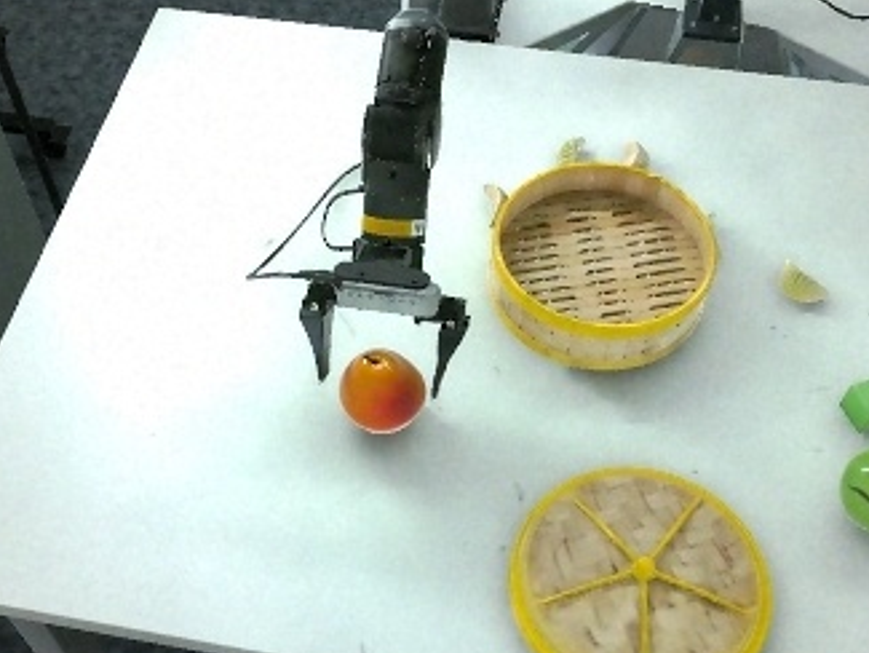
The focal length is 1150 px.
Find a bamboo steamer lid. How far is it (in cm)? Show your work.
Position in the image: (616, 614)
Opposite edges: (519, 531), (758, 651)
Size in pixels = sqrt((758 - 519)^2 + (651 - 531)^2) = 267 px
Real size ≈ 21.8 cm
Depth = focal length * real size / size in pixels = 1150 * 21.8 / 267 = 93.9 cm
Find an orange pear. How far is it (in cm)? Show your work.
Position in the image: (370, 400)
Opposite edges: (351, 361), (411, 421)
Size in pixels = sqrt((411 - 351)^2 + (421 - 361)^2) = 85 px
Real size ≈ 7.7 cm
Depth = focal length * real size / size in pixels = 1150 * 7.7 / 85 = 104.2 cm
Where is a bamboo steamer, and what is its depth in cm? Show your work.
Position in the image: (578, 322)
Opposite edges: (489, 264), (716, 264)
Size in pixels = 716 - 489 = 227 px
Real size ≈ 21.9 cm
Depth = focal length * real size / size in pixels = 1150 * 21.9 / 227 = 110.9 cm
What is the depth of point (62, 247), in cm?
122.0
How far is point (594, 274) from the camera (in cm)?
115.3
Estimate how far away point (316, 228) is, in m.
1.230
